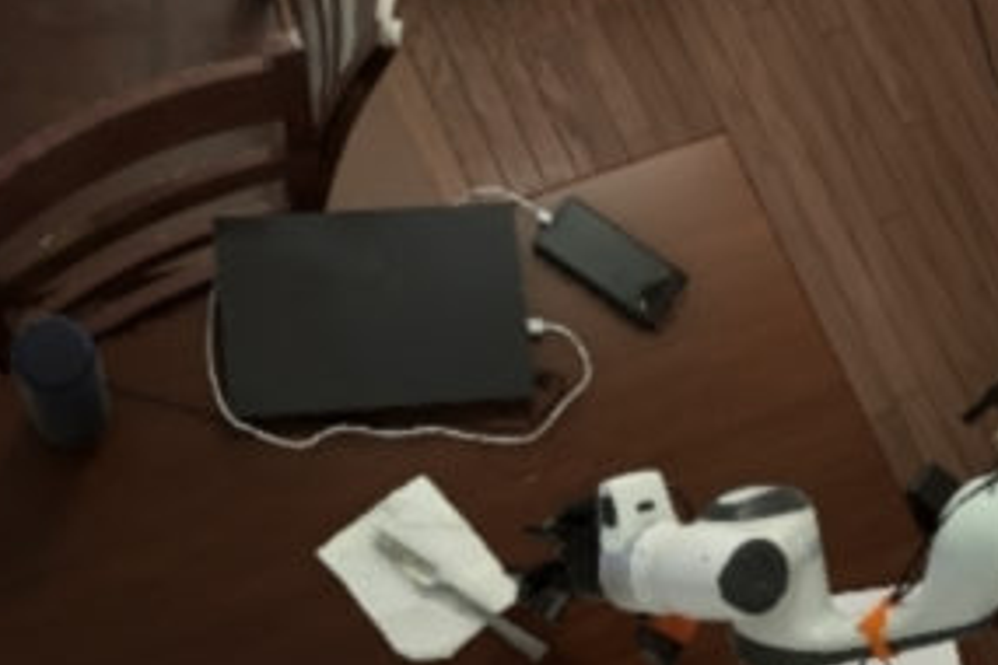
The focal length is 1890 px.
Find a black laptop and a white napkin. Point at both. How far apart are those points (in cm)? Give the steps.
Black laptop: at (309, 285), depth ≈ 202.4 cm
White napkin: at (414, 519), depth ≈ 200.0 cm
Gap in the image plane ≈ 27.7 cm
Depth gap = 202.4 − 200.0 = 2.4 cm
Total distance = √(gap in the image plane² + depth gap²) = √(27.7² + 2.4²) = 27.8 cm
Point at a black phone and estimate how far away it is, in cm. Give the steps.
Position in the image: (656, 285)
Opposite edges: (550, 222), (671, 306)
Apparent span = √((671 − 550)² + (306 − 222)²) = 147 px
Real span ≈ 16.5 cm
Distance = focal length × real span ÷ apparent span = 1890 × 16.5 ÷ 147 = 212.1 cm
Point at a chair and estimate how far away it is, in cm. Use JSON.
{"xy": [33, 194], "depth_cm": 187.9}
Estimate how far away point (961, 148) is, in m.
3.122
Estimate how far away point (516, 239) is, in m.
2.079
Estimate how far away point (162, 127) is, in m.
1.924
